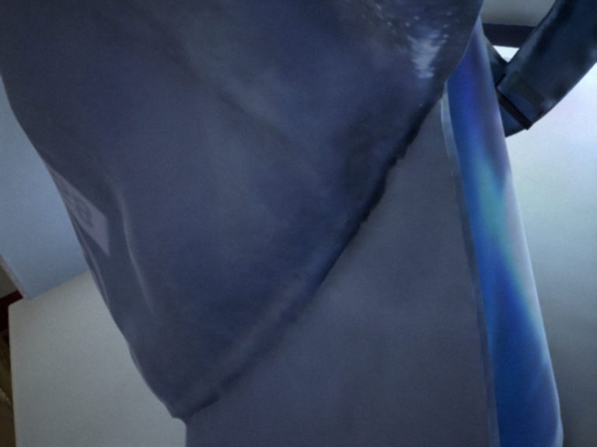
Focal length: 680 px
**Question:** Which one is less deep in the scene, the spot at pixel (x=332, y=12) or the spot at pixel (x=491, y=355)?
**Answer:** The spot at pixel (x=332, y=12).

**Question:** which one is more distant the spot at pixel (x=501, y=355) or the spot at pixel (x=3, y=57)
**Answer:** The spot at pixel (x=501, y=355).

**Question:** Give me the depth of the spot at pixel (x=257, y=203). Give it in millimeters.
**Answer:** 117 mm.

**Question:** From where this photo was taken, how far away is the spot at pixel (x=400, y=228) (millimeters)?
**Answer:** 115 mm.

